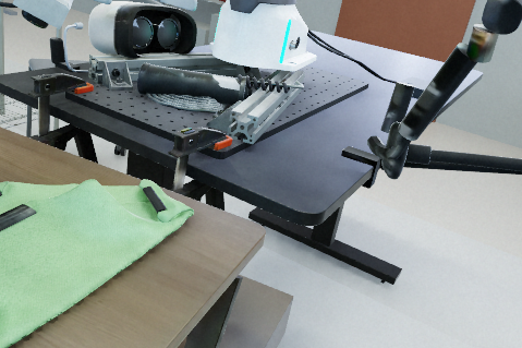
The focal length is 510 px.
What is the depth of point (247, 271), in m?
1.71
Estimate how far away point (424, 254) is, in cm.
200.2
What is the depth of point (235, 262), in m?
0.48
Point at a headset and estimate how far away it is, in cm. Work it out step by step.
Pixel: (112, 31)
Edge pixels: (118, 54), (134, 2)
Size in pixels = sqrt((134 - 118)^2 + (54 - 2)^2) = 54 px
Real size ≈ 9.1 cm
Depth = focal length * real size / size in pixels = 510 * 9.1 / 54 = 85.9 cm
